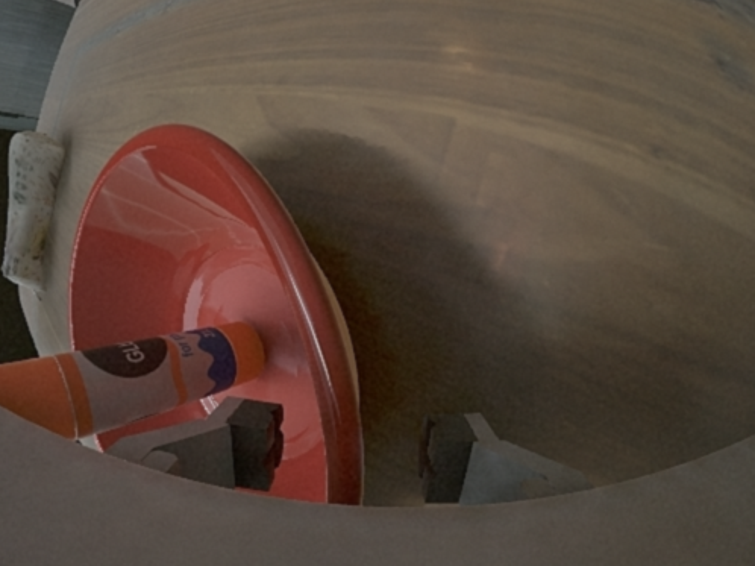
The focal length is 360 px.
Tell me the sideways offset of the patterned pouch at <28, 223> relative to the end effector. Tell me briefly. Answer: I'd say 381 millimeters to the left.
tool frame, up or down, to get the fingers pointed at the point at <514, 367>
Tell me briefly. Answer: Move the gripper up.
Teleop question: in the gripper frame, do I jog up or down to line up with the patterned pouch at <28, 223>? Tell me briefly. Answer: The gripper should go up.
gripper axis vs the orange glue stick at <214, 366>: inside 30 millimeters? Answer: No.
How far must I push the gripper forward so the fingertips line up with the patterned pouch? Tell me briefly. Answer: It's 196 millimeters.
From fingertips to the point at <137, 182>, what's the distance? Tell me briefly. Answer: Something like 111 millimeters.
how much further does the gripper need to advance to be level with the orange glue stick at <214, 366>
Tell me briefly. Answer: About 25 millimeters along the axis.
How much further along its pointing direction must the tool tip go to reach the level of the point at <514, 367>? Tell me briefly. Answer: Around 7 millimeters to go.
